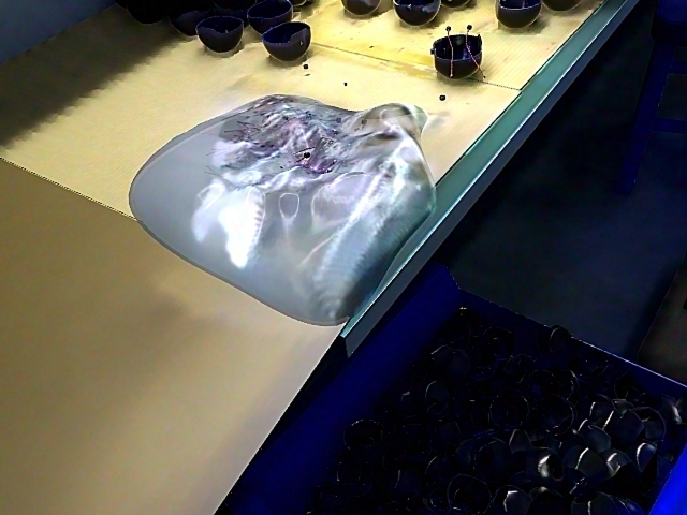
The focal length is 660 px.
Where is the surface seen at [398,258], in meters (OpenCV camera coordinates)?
(0.050, 0.000, 0.590)

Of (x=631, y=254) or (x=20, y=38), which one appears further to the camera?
(x=631, y=254)

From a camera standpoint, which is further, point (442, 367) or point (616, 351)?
point (616, 351)

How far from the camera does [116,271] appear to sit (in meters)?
0.62

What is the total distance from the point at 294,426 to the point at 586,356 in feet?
1.22

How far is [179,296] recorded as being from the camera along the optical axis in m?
0.59

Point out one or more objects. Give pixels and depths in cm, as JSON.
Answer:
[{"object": "translucent plastic bag", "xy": [345, 209], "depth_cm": 59.5}, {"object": "blue stool", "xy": [668, 23], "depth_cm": 139.9}, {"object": "dark blue shell", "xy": [293, 43], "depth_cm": 86.1}]

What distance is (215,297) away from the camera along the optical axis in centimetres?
57.9

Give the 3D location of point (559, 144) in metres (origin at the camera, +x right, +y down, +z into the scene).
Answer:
(0.623, -0.326, 1.895)

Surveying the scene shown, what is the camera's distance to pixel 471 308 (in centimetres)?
91.3

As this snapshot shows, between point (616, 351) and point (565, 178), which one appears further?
point (565, 178)

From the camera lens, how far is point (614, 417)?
28.84 inches

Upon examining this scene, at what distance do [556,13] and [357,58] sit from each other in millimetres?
278

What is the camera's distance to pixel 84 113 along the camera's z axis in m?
0.86

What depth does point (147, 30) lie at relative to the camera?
1.03 metres

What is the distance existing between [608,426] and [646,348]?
1.557 feet

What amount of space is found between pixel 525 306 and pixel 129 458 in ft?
3.77

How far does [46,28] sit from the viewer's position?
104.8 centimetres
